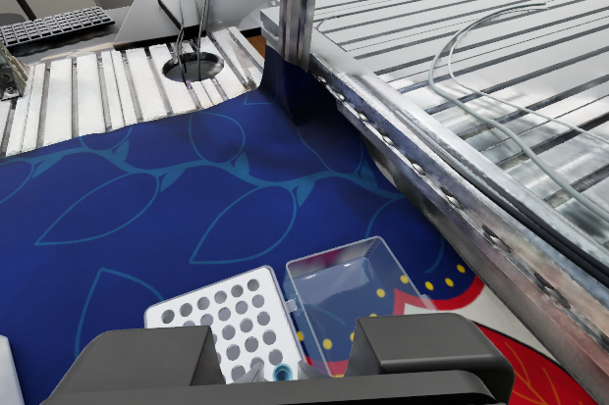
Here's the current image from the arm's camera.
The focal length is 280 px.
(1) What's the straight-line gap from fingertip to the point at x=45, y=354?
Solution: 0.187 m
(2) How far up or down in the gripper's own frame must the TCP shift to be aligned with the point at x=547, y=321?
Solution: Down 0.027 m
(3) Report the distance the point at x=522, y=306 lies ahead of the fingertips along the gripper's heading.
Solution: 0.067 m
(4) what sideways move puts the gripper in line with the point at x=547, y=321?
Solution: Right 0.196 m
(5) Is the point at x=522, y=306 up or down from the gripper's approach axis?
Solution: Down
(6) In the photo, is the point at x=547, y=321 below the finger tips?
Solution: No
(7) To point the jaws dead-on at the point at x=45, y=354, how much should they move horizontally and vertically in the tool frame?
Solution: Left 0.169 m and down 0.052 m
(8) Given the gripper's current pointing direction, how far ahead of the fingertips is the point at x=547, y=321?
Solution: 0.052 m
